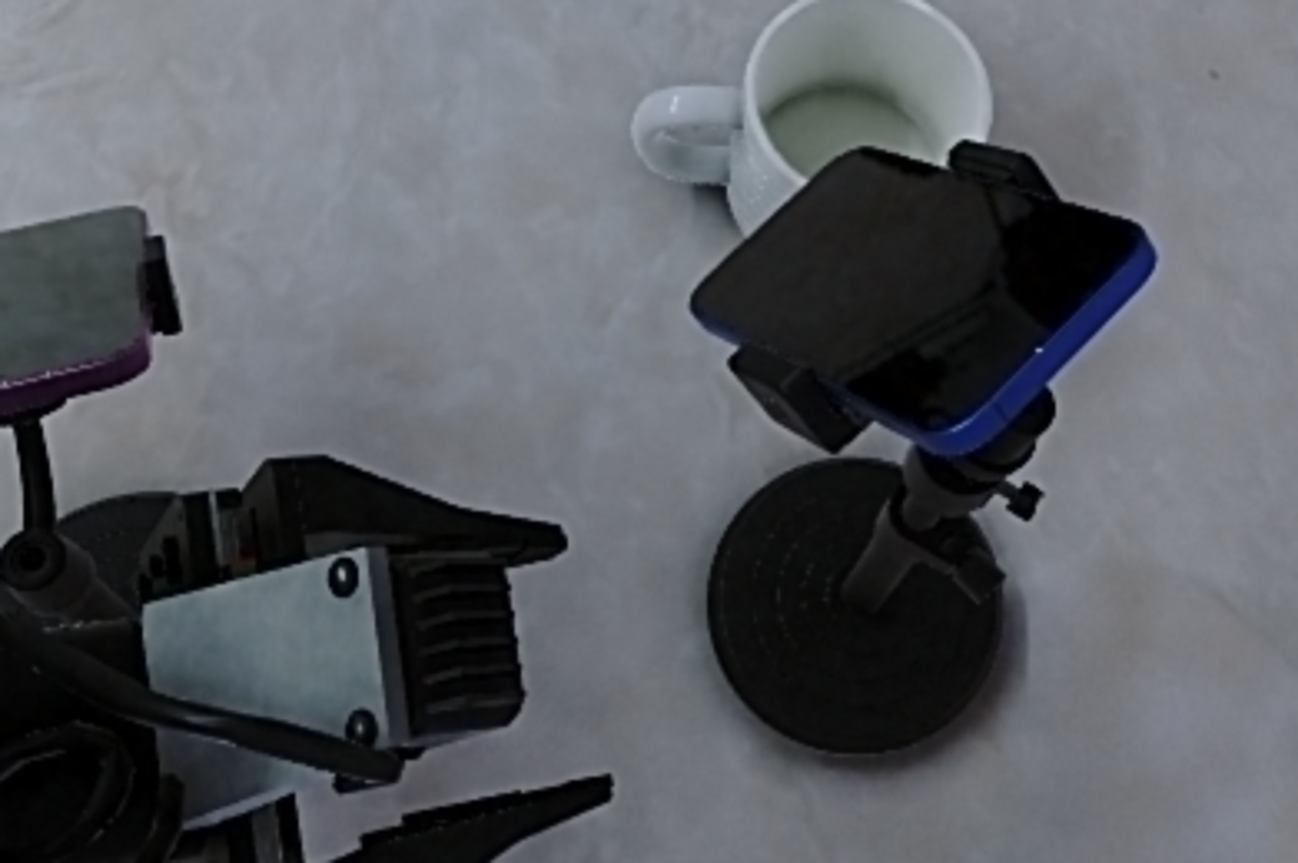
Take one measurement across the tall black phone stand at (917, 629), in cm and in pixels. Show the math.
Actual size ≈ 10.6 cm
Endpoints: (862, 458), (948, 723)
Apparent size = √((948 − 862)² + (723 − 458)²) = 279 px
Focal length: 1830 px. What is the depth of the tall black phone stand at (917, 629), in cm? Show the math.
Distance from the camera = focal length × actual size ÷ apparent size = 1830 × 10.6 ÷ 279 = 69.5 cm
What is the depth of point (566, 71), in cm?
77.4
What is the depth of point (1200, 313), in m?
0.784
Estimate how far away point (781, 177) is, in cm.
68.6
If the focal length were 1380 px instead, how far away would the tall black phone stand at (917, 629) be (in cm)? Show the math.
Distance from the camera = focal length × actual size ÷ apparent size = 1380 × 10.6 ÷ 279 = 52.4 cm
